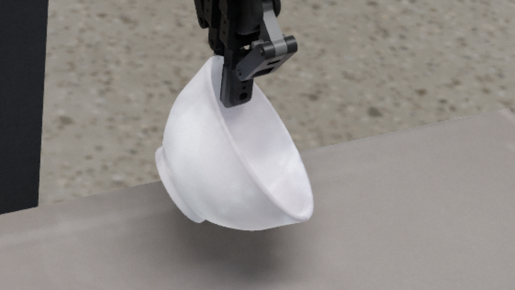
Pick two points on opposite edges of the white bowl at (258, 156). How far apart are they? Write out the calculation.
Real size ~ 11.1 cm
Edges: (183, 88), (268, 228)
Apparent size = sqrt((268 - 183)**2 + (228 - 88)**2) = 164 px
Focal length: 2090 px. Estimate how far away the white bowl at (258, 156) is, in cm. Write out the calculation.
Distance = focal length * real size / apparent size = 2090 * 11.1 / 164 = 141.5 cm
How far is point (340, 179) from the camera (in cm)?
157.7
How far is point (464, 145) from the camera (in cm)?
161.8
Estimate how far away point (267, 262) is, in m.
1.505
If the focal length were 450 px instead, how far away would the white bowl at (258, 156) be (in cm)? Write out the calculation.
Distance = focal length * real size / apparent size = 450 * 11.1 / 164 = 30.5 cm
